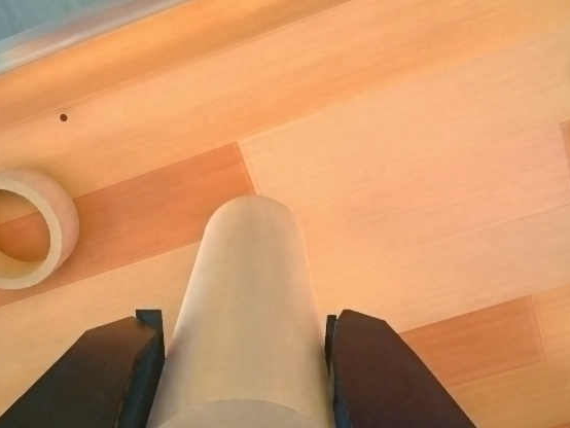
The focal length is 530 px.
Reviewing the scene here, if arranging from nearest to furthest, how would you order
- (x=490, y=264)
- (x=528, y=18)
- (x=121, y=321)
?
(x=121, y=321), (x=528, y=18), (x=490, y=264)

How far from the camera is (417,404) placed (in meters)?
0.068

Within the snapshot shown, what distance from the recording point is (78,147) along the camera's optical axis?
18.6cm

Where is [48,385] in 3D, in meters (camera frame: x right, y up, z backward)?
(-0.031, -0.023, -0.070)

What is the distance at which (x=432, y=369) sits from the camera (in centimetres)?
21.1

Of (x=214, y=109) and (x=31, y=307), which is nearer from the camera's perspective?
(x=214, y=109)

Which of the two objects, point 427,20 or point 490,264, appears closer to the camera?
point 427,20

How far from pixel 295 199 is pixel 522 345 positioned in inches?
4.12

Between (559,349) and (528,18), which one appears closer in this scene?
(528,18)

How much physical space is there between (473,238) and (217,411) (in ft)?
0.495

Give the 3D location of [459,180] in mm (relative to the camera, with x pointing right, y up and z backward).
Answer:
(61, 12, -189)

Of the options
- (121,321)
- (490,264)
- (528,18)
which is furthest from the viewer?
(490,264)

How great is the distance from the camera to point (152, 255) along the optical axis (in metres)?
0.198

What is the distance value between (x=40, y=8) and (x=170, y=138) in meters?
0.613

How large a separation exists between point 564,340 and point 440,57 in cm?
11.8

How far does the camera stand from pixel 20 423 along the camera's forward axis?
6.3cm

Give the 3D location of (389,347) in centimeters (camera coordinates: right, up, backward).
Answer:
(1.6, -2.0, -8.1)

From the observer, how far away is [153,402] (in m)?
0.077

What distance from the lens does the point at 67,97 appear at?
0.594 ft

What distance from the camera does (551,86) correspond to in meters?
0.180

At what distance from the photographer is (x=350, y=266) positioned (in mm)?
199

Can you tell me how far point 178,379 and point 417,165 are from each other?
0.442ft
